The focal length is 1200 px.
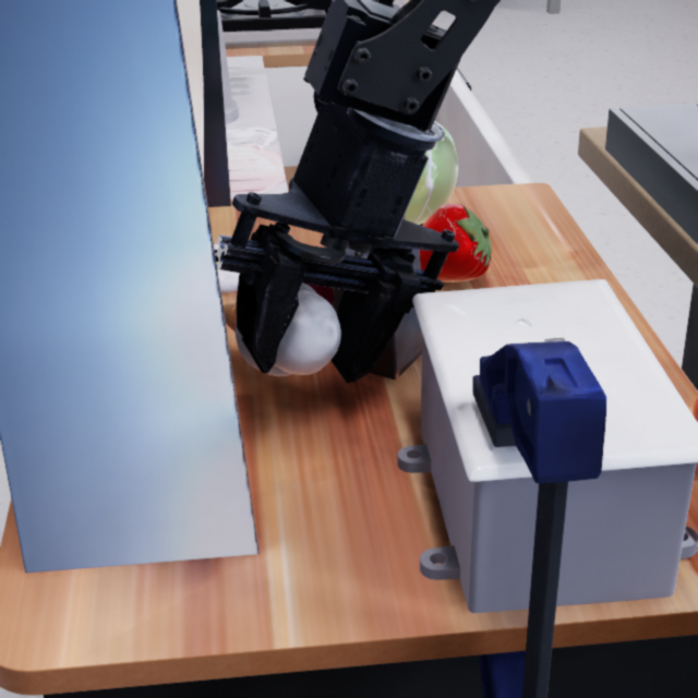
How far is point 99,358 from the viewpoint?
15.20 inches

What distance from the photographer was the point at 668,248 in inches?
29.00

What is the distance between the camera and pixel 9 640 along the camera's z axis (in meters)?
0.40

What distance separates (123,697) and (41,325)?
15.9cm

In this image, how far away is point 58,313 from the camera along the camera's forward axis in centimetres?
37.7

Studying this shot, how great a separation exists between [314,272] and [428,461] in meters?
0.09

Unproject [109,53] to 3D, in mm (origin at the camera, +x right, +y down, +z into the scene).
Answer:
(-68, -84, 340)

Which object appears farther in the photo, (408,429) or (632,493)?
(408,429)

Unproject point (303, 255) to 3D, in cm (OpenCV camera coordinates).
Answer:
(-1.7, -3.5, 44.5)

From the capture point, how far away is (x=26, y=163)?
1.156 feet

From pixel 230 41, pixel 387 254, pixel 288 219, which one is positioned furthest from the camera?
pixel 230 41

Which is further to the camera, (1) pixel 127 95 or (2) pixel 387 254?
(2) pixel 387 254

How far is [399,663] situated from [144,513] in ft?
0.39

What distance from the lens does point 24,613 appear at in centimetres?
40.6

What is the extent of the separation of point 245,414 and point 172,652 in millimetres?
145

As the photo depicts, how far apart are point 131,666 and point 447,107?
68.9cm

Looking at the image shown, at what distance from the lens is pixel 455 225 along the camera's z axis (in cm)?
59.8

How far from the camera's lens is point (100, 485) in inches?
16.14

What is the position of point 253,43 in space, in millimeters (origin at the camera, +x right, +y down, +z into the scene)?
(-82, -263, 1031)

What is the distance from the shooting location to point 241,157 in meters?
0.79

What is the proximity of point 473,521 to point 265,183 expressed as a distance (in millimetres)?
410

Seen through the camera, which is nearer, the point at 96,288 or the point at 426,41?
the point at 96,288

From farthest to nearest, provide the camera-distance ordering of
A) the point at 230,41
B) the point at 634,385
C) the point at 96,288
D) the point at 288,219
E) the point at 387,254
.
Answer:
the point at 230,41 > the point at 387,254 > the point at 288,219 > the point at 634,385 > the point at 96,288
